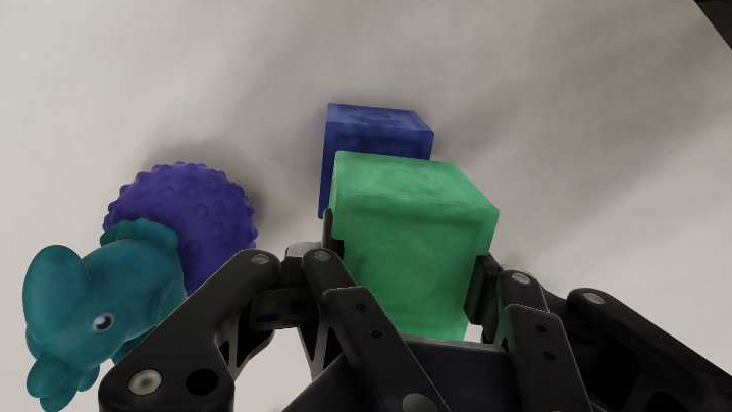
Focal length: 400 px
Camera-to-point [617, 319] range (centimeters)? No need to be exact. 12
What's the as-the-crow-flies distance from the teal toy located at [65, 339] to point [136, 145] (centimeters)? No need to be exact. 15
Looking at this photo, what's the depth of point [319, 327] (centimeters)? No need to be exact. 10
Tell me: point [721, 403] or the teal toy located at [65, 339], which is nearer the camera? point [721, 403]
What's the camera depth reading for point [208, 67] (centimeters)? No need to be exact. 23
Point [136, 145] is how far from the camera (centimeters)? No need to be exact. 24
Depth to point [648, 333], please. Answer in centimeters. No need to be exact. 11
Find the distance between point [607, 340] and the camera. Answer in centimeters. No need to be exact. 13
